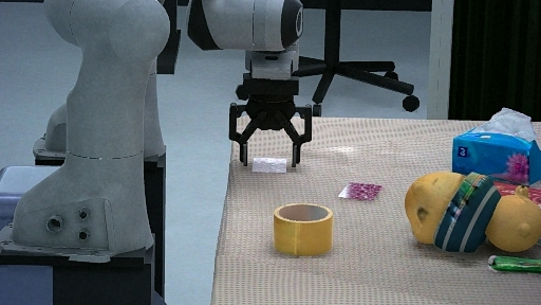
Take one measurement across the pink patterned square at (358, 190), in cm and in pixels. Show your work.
Physical size ≈ 5.7 cm
Opposite edges: (343, 189), (378, 193)
Apparent size = √((378 - 343)² + (193 - 189)²) = 35 px
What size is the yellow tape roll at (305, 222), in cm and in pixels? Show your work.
Physical size ≈ 8.5 cm
Opposite edges: (273, 229), (332, 229)
Apparent size = 332 - 273 = 59 px
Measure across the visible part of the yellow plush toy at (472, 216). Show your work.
Physical size ≈ 11.7 cm
Opposite edges: (472, 171), (472, 251)
Apparent size = 251 - 171 = 80 px
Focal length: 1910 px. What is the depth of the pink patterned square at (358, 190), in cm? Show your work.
Distance = focal length · physical size / apparent size = 1910 · 5.7 / 35 = 311.1 cm
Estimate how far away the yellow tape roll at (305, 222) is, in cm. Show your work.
Distance = focal length · physical size / apparent size = 1910 · 8.5 / 59 = 275.2 cm
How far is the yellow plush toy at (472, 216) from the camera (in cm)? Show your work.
Distance = focal length · physical size / apparent size = 1910 · 11.7 / 80 = 279.3 cm
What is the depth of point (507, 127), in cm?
320.0
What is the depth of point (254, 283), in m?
2.638
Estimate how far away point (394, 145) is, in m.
3.358
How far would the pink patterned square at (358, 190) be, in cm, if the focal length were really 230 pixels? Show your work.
Distance = focal length · physical size / apparent size = 230 · 5.7 / 35 = 37.5 cm
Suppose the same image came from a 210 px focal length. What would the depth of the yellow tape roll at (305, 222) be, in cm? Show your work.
Distance = focal length · physical size / apparent size = 210 · 8.5 / 59 = 30.3 cm
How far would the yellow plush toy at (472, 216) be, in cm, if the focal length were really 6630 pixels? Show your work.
Distance = focal length · physical size / apparent size = 6630 · 11.7 / 80 = 969.6 cm
